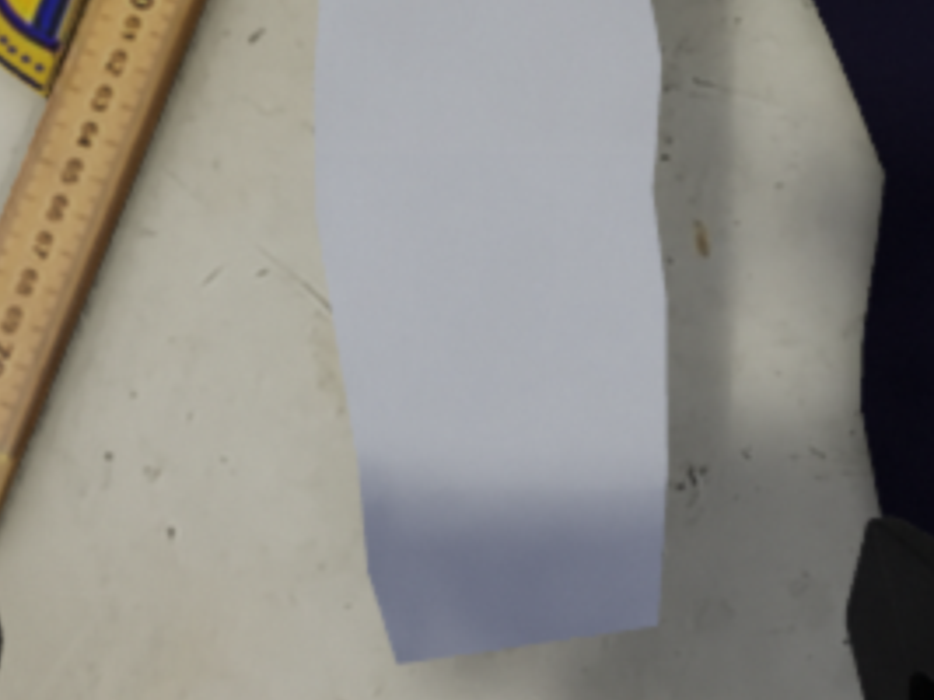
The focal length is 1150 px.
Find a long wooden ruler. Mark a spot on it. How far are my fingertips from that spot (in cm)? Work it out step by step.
Where the fingertips would meet: at (421, 580), depth ≈ 11.6 cm
Long wooden ruler: at (124, 43), depth ≈ 29.7 cm
Forward = object depth - fingertip depth = 29.7 - 11.6 = 18.1 cm
Right of the fingertips ≈ -7.7 cm
Down from the fingertips ≈ -9.3 cm
Total distance = √(forward² + right² + down²) = √(18.1² + (-7.7)² + (-9.3)²) = 21.8 cm
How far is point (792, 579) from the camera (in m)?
0.28
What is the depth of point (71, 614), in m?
0.29
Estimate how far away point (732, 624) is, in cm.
28.0
